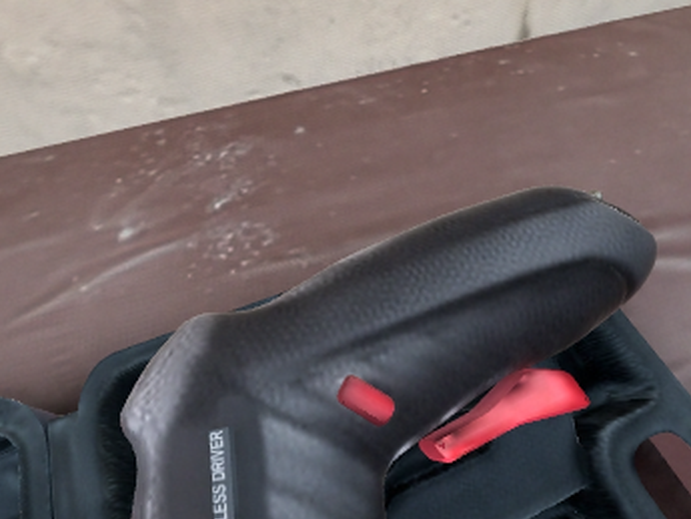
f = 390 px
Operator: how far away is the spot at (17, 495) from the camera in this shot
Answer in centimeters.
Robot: 12 centimeters
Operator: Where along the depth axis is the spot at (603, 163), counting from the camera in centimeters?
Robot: 21 centimeters
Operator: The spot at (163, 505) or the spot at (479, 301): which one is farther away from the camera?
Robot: the spot at (479, 301)
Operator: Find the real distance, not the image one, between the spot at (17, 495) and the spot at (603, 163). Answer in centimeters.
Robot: 29 centimeters
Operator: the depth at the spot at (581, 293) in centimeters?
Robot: 10 centimeters
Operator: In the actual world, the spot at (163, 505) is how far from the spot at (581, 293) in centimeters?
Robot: 10 centimeters
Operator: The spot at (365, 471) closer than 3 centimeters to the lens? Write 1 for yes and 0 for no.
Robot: 0
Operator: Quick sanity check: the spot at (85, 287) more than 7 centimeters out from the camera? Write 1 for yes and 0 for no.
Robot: 1
